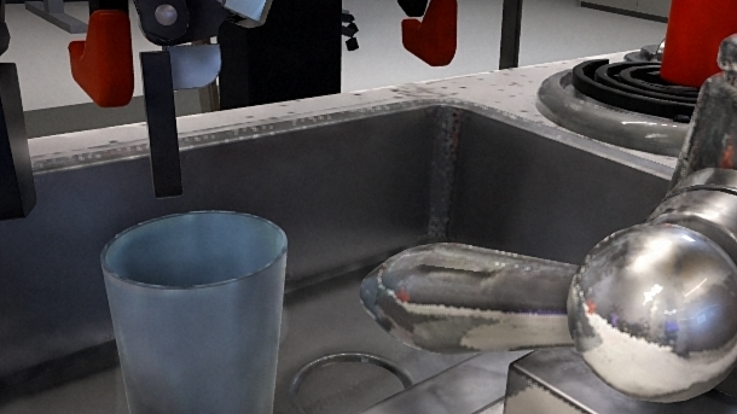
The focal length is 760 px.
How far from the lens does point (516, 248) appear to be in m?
0.335

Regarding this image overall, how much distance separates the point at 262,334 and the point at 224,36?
1.295 feet

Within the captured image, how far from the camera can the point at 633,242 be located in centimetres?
10.0

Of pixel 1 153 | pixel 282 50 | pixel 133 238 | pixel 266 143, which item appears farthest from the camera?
pixel 282 50

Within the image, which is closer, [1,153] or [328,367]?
[1,153]

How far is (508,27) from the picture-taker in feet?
1.852

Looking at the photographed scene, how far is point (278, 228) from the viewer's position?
0.227 m

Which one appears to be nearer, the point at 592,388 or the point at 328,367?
the point at 592,388

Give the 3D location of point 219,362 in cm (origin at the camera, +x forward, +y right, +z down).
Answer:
(20.8, -3.9, 4.1)

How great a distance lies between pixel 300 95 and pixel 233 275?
351mm

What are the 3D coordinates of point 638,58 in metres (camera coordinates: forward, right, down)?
(0.461, 0.170, -0.094)

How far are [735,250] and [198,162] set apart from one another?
0.218 m

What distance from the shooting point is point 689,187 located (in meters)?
0.117

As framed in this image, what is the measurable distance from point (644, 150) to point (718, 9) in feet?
0.253

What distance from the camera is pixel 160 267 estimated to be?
0.238 metres

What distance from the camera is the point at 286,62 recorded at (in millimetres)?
562

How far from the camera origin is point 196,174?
289 millimetres
